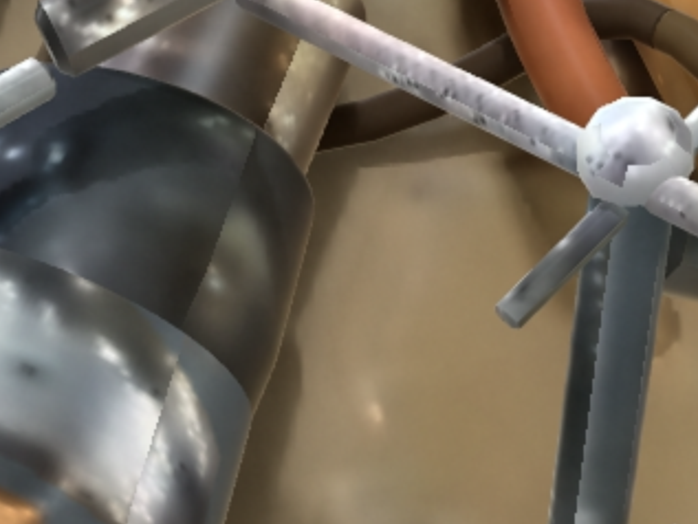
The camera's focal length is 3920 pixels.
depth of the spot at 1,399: 39 cm
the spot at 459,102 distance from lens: 37 cm
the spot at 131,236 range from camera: 40 cm
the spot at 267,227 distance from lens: 41 cm
